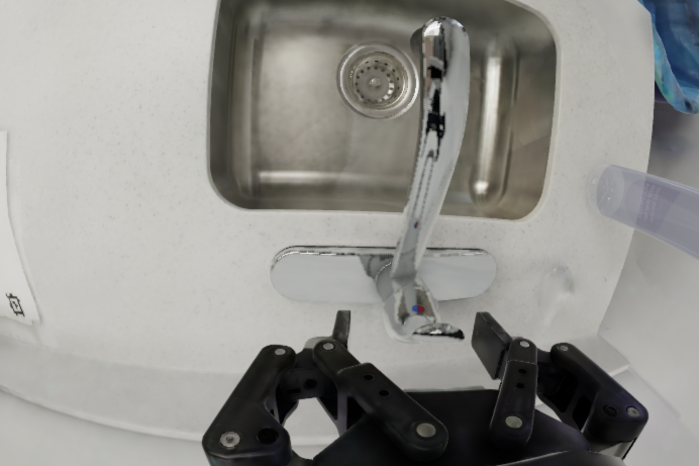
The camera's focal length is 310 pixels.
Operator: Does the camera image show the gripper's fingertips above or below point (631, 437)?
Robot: above
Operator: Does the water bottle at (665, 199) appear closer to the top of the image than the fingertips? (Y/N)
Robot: Y
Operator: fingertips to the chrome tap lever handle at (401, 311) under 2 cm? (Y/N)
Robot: N
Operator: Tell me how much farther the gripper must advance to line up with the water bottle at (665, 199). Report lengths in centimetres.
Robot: approx. 6.2 cm
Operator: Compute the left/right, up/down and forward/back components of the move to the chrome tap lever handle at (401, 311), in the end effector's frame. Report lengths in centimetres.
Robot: right: 0.1 cm, down: 1.8 cm, forward: 5.2 cm
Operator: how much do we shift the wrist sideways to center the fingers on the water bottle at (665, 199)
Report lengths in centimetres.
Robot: right: 29.5 cm
